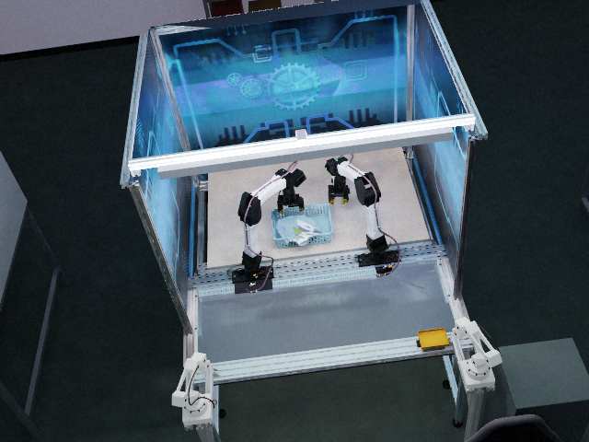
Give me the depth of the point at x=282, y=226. Maybe 3.46 m.
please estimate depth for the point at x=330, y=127 3.74 m.
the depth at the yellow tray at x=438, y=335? Looks like 2.95 m.
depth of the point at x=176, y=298 It's 2.96 m away.
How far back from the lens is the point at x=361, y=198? Estimated at 3.08 m.
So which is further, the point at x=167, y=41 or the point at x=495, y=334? The point at x=495, y=334, it's more distant.
